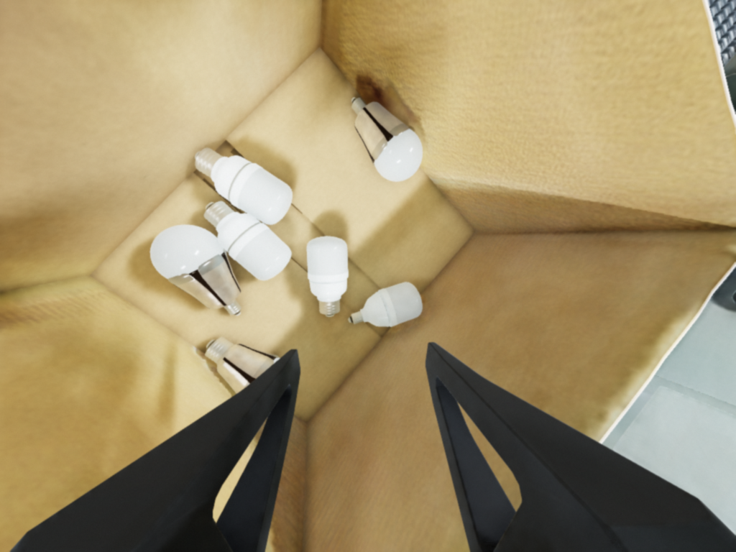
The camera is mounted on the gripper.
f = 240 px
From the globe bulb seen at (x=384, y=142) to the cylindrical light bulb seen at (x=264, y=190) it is 14 centimeters.
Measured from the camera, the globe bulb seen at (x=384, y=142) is 26 centimeters away.
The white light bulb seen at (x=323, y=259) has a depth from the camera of 26 centimeters.
